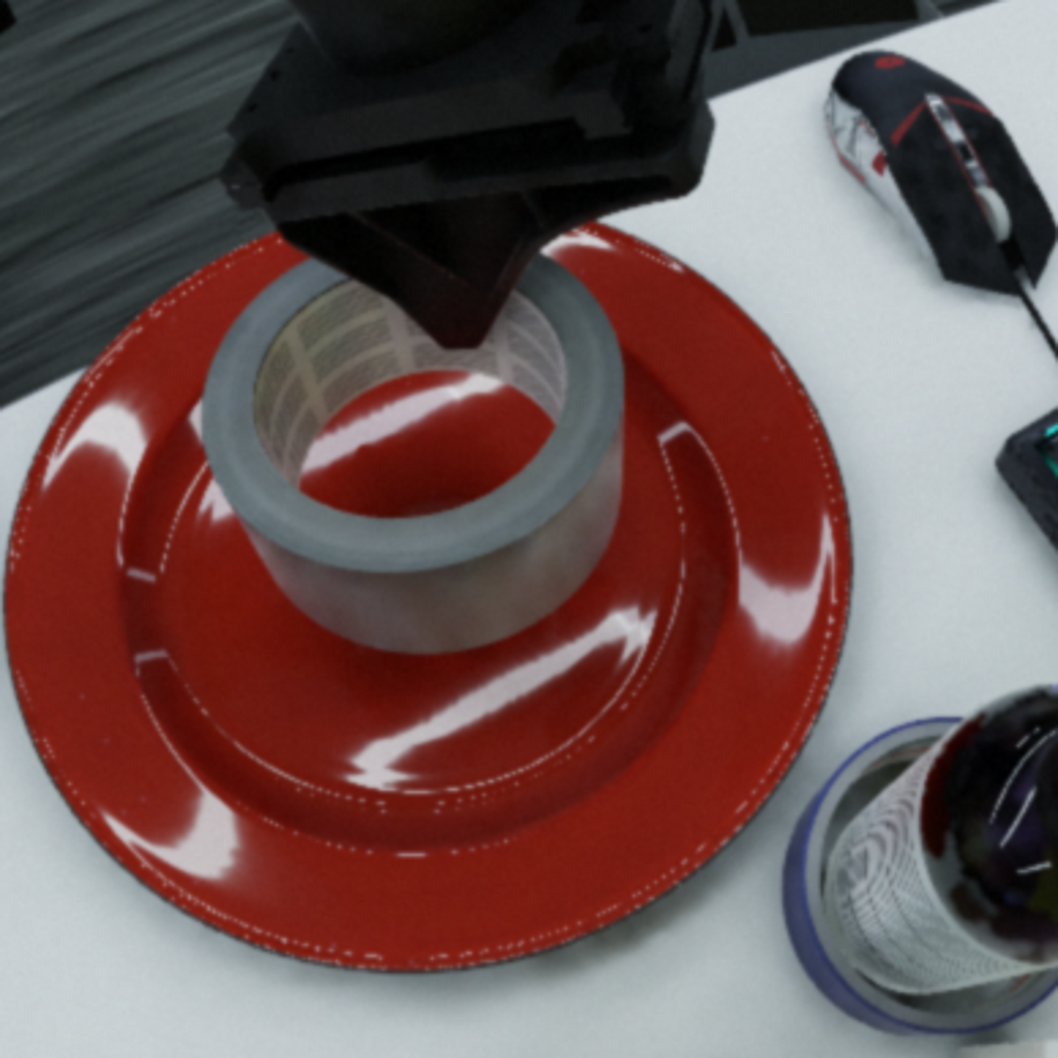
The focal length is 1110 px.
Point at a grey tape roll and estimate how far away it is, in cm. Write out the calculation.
Position in the image: (560, 336)
Edges: (207, 460), (621, 450)
Span in pixels = √((621 - 207)² + (460 - 450)²) = 414 px
Actual span ≈ 9.7 cm
Depth = focal length × actual span / span in pixels = 1110 × 9.7 / 414 = 26.0 cm
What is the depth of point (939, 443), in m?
0.348
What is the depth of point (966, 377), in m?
0.360
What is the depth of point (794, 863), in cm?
27.2
